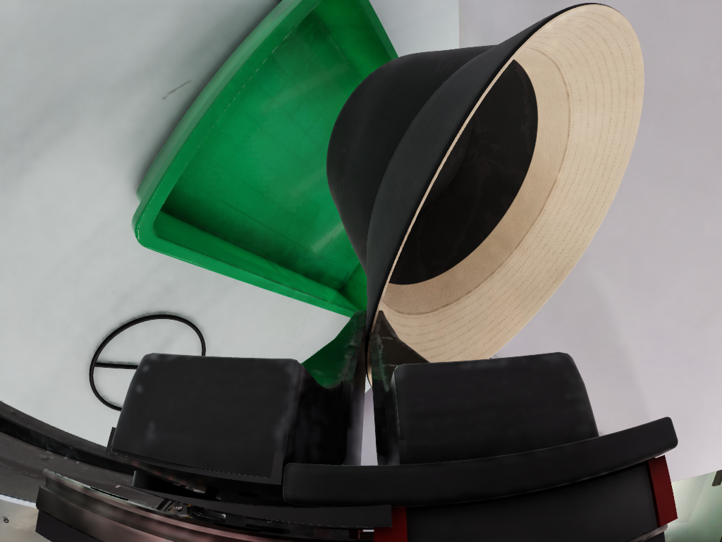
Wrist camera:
- Could you check which is nearer to the camera, the point at (x=149, y=204) or the black wire hat stand at (x=122, y=328)?
- The point at (x=149, y=204).
- Could you check which is nearer to the camera, the bucket hat at (x=519, y=164) or the point at (x=369, y=118)?
- The point at (x=369, y=118).
- Could you check which is nearer to the camera, the point at (x=483, y=278) or the point at (x=486, y=79)?
- The point at (x=486, y=79).
- Could you check which is nearer to the camera, the point at (x=227, y=97) or the point at (x=426, y=302)?
- The point at (x=227, y=97).
